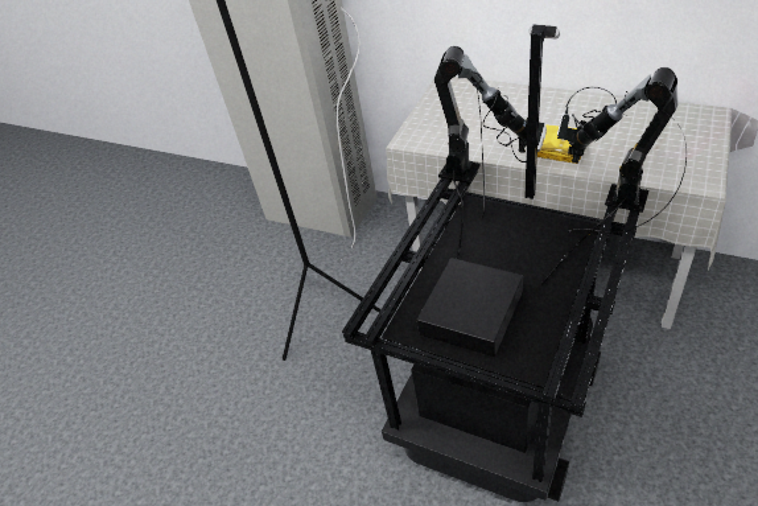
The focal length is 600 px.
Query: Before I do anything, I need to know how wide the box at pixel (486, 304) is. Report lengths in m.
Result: 0.24 m.
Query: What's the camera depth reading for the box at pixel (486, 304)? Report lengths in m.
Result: 1.71 m.
